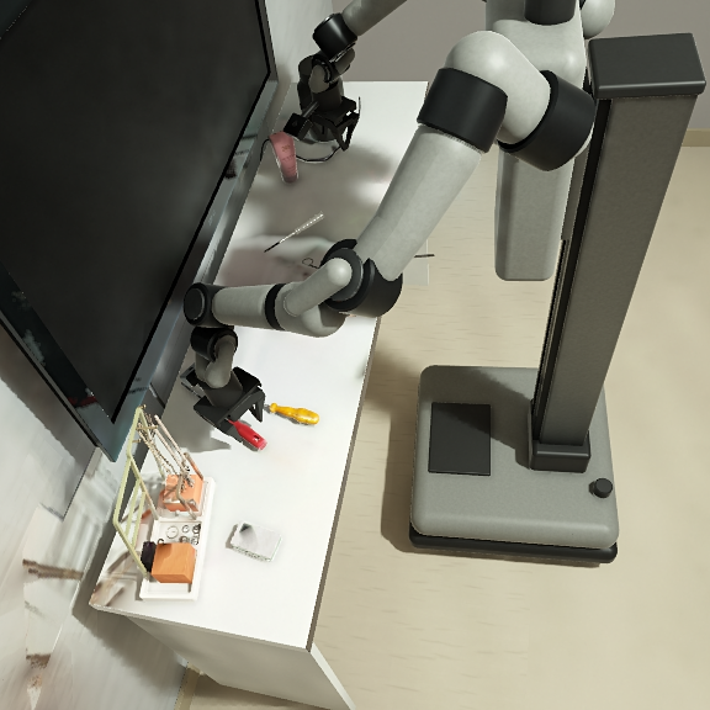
The orange box at (168, 561) is approximately 6.3 cm in width.
The orange box at (168, 561) and the white jewelry tray at (153, 587) are 6.1 cm apart.
The pink tube at (277, 139) appears at a camera distance of 150.8 cm.
